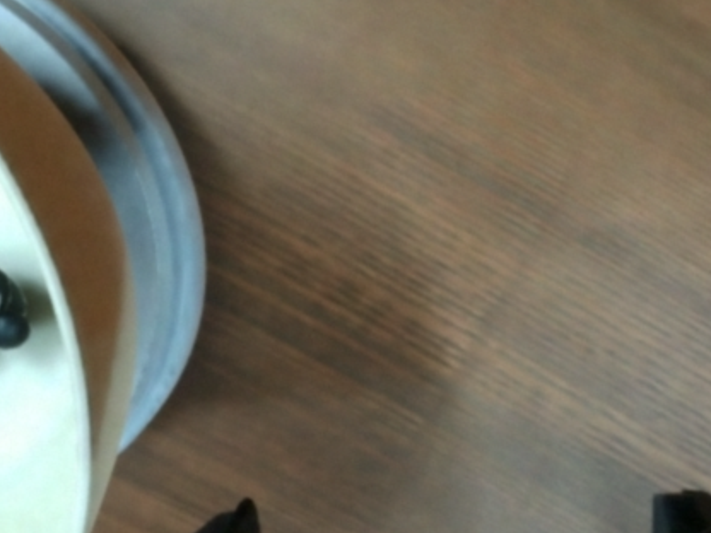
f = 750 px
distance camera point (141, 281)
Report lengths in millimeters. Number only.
183
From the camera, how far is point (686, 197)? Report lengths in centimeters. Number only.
20.0
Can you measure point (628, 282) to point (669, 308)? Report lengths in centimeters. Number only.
1.5
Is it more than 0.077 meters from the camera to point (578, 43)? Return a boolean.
True
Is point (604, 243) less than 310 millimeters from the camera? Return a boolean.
True
